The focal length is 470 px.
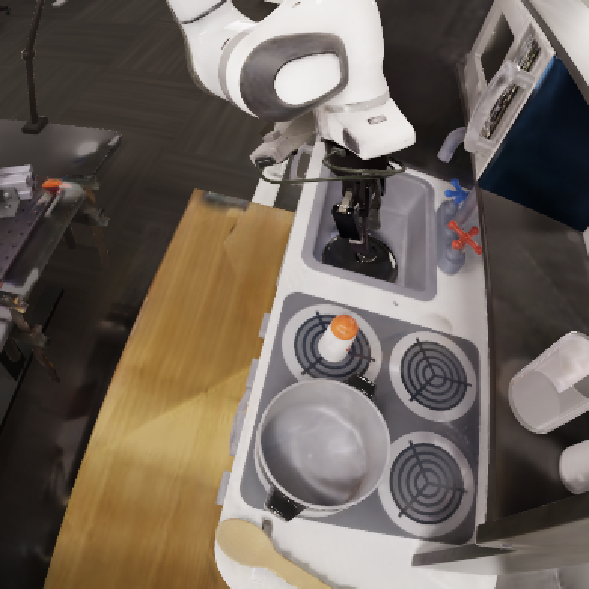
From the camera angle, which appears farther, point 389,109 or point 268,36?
point 389,109

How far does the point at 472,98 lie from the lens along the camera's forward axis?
504 millimetres

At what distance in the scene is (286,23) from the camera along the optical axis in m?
0.387

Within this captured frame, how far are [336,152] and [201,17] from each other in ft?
0.690

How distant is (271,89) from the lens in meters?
0.396

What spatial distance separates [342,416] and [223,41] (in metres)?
0.403

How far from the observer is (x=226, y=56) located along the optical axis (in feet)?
1.336

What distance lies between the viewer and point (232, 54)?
0.400 meters

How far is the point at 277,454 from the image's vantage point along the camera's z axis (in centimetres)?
44.7

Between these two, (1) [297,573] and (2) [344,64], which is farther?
(2) [344,64]

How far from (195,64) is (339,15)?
0.169 meters

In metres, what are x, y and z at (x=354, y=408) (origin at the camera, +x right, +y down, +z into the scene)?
(0.061, 0.114, 0.458)

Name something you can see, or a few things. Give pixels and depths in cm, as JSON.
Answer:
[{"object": "clear container", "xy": [562, 375], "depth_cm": 24.2}, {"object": "wooden spoon", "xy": [243, 538], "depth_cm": 38.9}, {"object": "microwave door", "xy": [502, 39], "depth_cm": 46.2}, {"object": "grey pot", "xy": [338, 463], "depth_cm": 45.3}]

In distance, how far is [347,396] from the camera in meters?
0.452

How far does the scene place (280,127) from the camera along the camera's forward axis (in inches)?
22.18

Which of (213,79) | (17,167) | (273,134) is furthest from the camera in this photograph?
(17,167)

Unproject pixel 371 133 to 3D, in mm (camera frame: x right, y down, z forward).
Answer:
(78, -164, 456)
